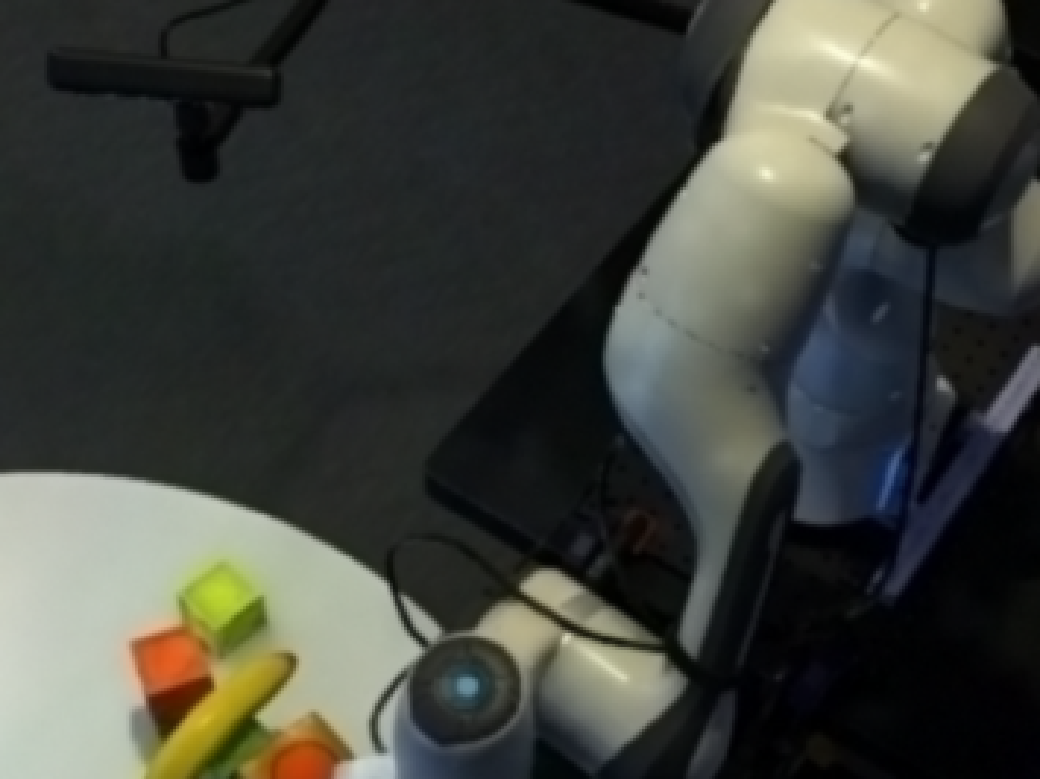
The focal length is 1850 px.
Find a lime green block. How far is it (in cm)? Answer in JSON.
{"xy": [238, 616], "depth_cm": 160.3}
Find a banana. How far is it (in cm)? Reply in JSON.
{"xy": [186, 771], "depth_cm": 142.4}
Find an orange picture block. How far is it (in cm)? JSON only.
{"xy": [288, 762], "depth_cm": 140.1}
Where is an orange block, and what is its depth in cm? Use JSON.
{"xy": [165, 663], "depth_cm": 150.3}
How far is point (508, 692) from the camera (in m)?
1.09
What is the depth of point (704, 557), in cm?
108.4
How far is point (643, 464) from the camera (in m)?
1.71
